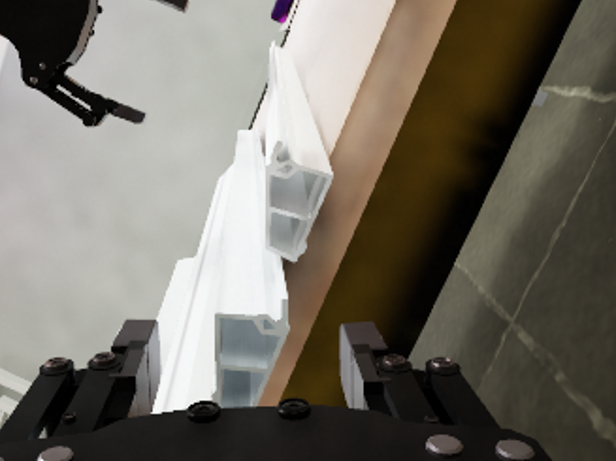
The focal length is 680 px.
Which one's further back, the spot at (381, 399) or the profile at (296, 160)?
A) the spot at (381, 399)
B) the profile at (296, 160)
B)

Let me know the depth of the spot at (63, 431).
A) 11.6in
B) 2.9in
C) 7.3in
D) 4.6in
D)

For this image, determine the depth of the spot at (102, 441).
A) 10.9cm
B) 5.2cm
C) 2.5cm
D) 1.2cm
A)

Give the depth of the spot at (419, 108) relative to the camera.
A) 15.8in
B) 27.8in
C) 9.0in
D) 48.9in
C)

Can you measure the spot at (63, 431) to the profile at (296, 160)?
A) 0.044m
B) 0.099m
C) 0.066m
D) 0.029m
B)

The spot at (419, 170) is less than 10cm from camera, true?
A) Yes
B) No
B)

